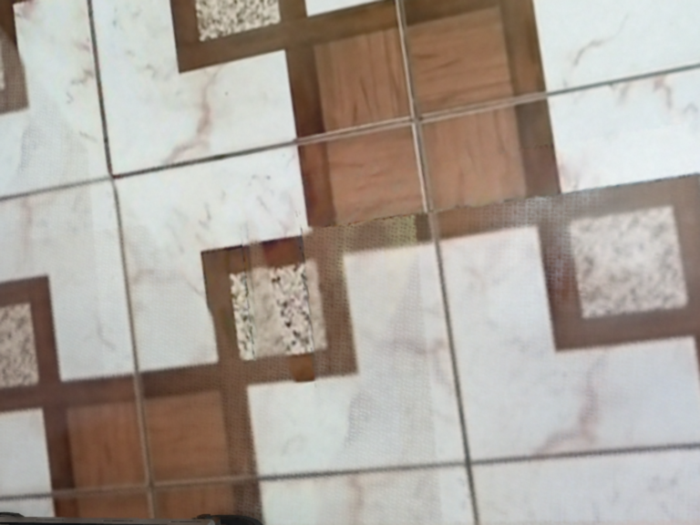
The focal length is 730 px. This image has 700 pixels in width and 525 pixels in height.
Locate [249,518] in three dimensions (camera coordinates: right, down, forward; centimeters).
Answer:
(-15.1, 38.3, 108.7)

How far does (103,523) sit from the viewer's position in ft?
2.809

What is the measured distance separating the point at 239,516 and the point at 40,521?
310 mm

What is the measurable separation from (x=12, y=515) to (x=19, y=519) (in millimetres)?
337

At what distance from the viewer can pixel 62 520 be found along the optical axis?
0.878m

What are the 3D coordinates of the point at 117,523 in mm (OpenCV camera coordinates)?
(-274, 307, 853)

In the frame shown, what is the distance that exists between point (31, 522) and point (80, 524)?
0.223 feet

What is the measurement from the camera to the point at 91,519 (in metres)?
0.878

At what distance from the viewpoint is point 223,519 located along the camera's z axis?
109.4 centimetres

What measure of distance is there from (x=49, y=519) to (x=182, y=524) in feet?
0.603

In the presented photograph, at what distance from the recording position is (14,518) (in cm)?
90.4

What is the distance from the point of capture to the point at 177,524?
2.735 feet

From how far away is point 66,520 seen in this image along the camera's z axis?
877 mm

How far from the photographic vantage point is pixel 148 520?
85.5cm

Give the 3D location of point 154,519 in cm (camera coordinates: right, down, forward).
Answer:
(-23.1, 30.4, 85.7)

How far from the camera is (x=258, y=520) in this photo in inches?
42.13
